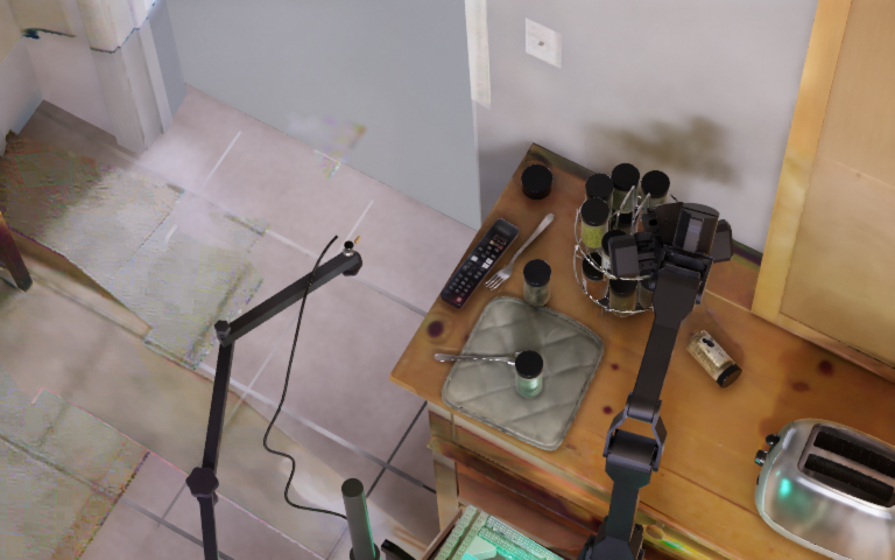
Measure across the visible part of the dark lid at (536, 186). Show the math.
Physical size ≈ 5.8 cm
Edge pixels: (536, 164), (536, 199)
Apparent size = 199 - 164 = 35 px
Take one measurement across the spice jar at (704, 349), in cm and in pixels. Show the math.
Physical size ≈ 7.3 cm
Edge pixels: (693, 337), (723, 369)
Apparent size = √((723 - 693)² + (369 - 337)²) = 44 px
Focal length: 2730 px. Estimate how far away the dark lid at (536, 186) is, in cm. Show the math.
Depth = focal length · physical size / apparent size = 2730 · 5.8 / 35 = 452.4 cm
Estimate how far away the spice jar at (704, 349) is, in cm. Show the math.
Depth = focal length · physical size / apparent size = 2730 · 7.3 / 44 = 452.9 cm
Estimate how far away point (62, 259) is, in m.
5.471
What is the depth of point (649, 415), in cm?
393.1
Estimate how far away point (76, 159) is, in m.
5.567
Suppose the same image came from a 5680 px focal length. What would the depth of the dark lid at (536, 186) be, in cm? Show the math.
Depth = focal length · physical size / apparent size = 5680 · 5.8 / 35 = 941.3 cm
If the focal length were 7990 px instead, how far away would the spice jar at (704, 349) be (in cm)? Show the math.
Depth = focal length · physical size / apparent size = 7990 · 7.3 / 44 = 1325.6 cm
